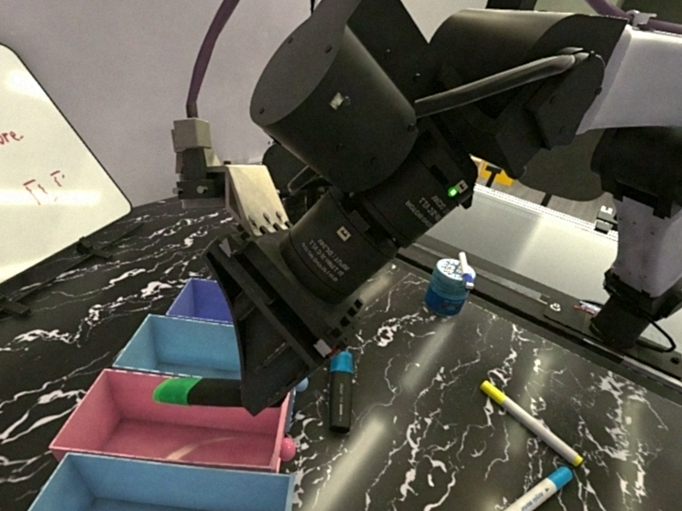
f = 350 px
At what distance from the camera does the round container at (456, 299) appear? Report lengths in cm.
55.2
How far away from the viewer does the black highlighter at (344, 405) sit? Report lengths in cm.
38.4
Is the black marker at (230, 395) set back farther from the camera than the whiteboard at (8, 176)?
Nope
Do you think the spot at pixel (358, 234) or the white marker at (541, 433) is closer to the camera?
spot at pixel (358, 234)
